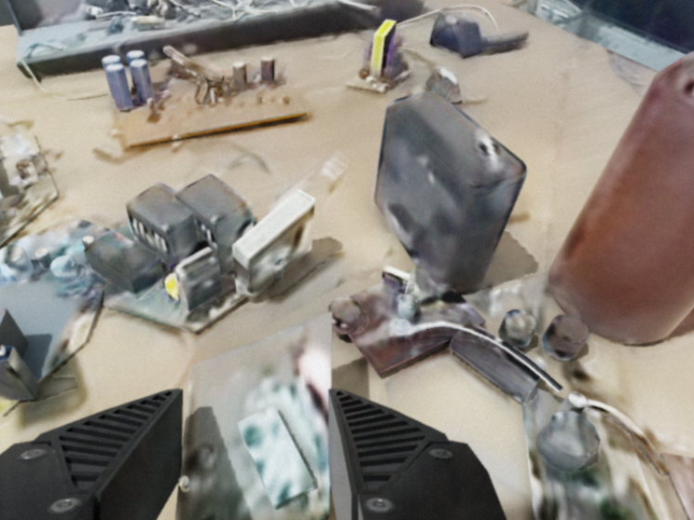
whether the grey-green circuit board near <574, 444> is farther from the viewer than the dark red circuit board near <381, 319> no
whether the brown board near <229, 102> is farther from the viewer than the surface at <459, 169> yes
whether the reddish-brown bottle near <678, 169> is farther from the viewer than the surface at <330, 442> yes
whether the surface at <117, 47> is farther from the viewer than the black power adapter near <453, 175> yes
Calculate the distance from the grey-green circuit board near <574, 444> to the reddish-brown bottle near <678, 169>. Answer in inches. 4.3 in
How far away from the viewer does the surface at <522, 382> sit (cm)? 22.2 cm
